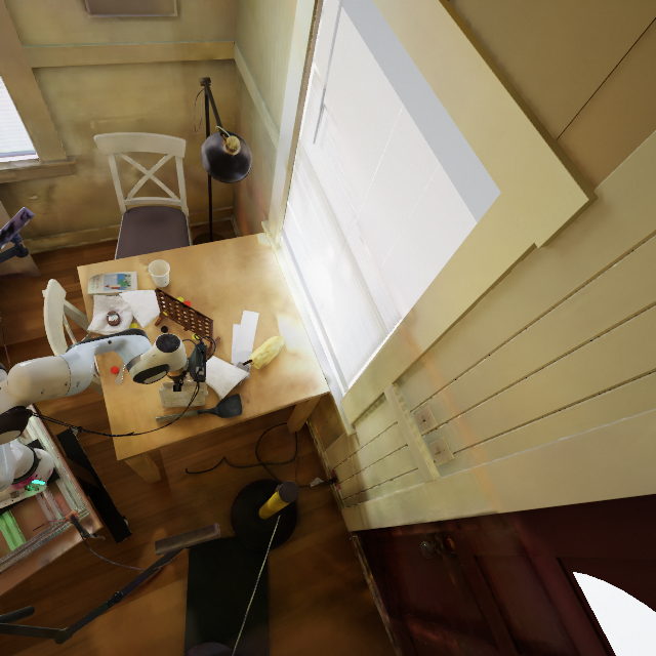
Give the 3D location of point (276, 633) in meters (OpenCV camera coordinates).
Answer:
(-0.252, 1.487, 2.138)

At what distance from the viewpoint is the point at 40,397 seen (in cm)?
107.0

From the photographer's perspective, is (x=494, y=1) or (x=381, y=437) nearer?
(x=494, y=1)

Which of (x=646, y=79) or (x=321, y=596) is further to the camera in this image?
(x=321, y=596)

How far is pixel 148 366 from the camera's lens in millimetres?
1316

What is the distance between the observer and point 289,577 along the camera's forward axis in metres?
2.257

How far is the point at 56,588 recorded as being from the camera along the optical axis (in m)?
2.042

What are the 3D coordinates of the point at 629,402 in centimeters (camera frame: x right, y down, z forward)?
(49.3, 12.1, 71.8)

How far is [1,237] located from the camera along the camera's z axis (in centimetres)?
132.4

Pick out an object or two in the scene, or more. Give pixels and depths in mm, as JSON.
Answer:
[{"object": "folded cloth", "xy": [105, 302], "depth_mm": 1906}, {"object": "paperback book", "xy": [94, 285], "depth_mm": 1922}, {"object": "white napkin", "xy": [147, 306], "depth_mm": 1942}, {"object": "chair", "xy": [137, 237], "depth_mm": 2400}, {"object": "white paper strips", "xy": [250, 322], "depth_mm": 2026}, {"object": "brown game rack", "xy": [180, 305], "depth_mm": 1733}]

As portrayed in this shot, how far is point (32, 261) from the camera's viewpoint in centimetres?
259.1

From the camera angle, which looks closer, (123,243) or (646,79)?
(646,79)

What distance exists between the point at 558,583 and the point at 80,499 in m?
1.514

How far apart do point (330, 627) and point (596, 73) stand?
2460 mm

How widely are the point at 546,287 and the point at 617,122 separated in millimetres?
285

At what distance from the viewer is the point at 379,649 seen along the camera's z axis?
2198 millimetres

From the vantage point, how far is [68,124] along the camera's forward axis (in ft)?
7.008

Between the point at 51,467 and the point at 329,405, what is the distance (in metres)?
1.187
